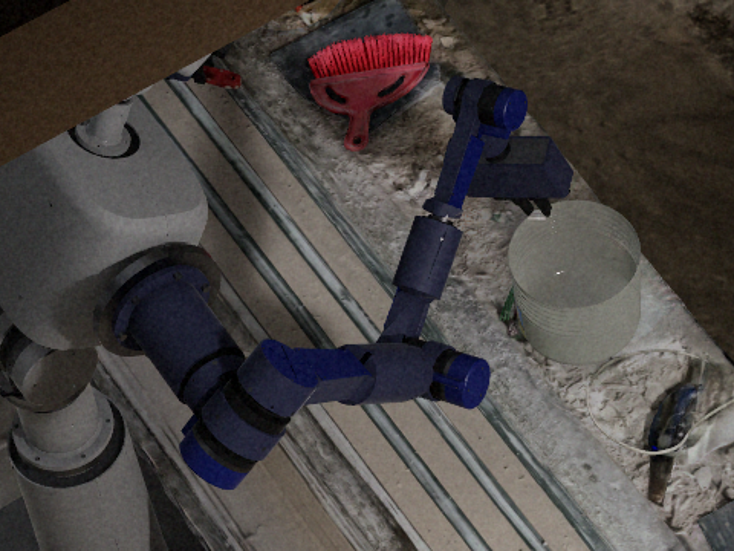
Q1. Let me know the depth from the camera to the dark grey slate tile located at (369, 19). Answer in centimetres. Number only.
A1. 466

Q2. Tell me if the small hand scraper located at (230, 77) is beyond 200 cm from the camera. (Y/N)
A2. Y

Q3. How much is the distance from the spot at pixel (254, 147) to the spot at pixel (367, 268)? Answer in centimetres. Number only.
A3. 28

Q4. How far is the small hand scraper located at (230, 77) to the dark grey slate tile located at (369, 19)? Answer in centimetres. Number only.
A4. 27

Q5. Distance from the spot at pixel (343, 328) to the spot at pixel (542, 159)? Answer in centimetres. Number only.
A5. 43

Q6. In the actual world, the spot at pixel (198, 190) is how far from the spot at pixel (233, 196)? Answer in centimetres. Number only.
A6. 73

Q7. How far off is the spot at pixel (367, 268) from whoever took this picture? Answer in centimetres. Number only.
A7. 438

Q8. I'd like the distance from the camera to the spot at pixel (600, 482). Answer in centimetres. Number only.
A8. 416

